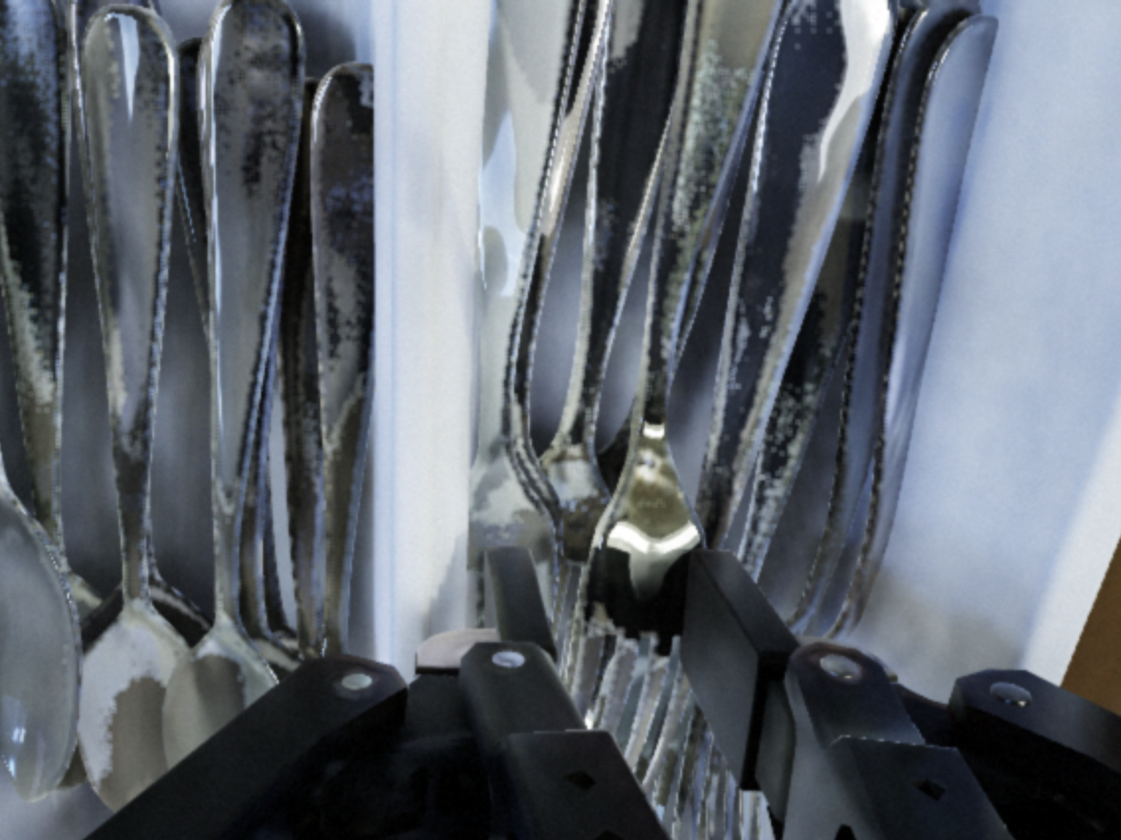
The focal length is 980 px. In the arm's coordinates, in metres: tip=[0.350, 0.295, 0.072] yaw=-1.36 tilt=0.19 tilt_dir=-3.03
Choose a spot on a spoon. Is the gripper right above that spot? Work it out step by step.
Spoon: pixel (24, 726)
Going straight down, the gripper lands at: (592, 527)
Gap right in the image ≈ -0.108 m
Gap up in the image ≈ -0.043 m
Image right, in the arm's axes = (cos(yaw), sin(yaw)) = (cos(-1.36), sin(-1.36)) = (0.209, -0.978)
Image up, in the arm's axes = (-sin(yaw), cos(yaw)) = (0.978, 0.209)
Move = gap right · image right + gap up · image up = -0.108 · (0.209, -0.978) + (-0.043) · (0.978, 0.209) = (-0.065, 0.097) m
New position = tip + move = (0.350, 0.295) + (-0.065, 0.097) = (0.285, 0.392) m
Distance to move = √((-0.065)² + 0.097²) = 0.117 m
Lined up (within 0.02 m)? 0.117 ≥ 0.02, so no
